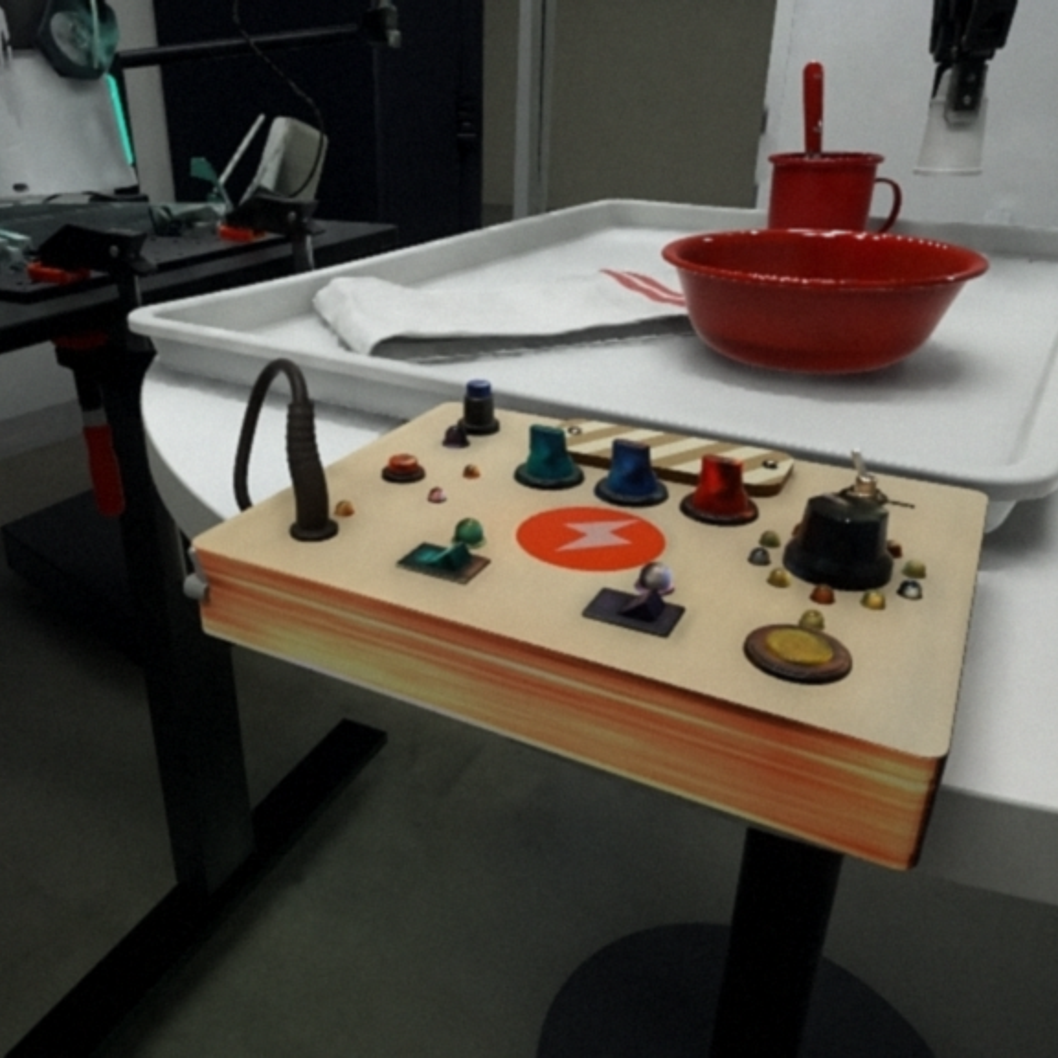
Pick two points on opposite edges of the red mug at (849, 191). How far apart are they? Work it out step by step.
Physical size ≈ 11.3 cm
Endpoints: (769, 190), (901, 193)
Size in pixels = √((901 - 769)² + (193 - 190)²) = 132 px
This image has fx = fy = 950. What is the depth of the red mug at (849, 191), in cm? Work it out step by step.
Distance = focal length × physical size / size in pixels = 950 × 11.3 / 132 = 81.3 cm
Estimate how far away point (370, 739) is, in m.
1.296
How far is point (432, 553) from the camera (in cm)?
25.8
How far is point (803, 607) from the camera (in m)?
0.233
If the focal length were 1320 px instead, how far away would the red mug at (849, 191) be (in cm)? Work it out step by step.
Distance = focal length × physical size / size in pixels = 1320 × 11.3 / 132 = 113.0 cm
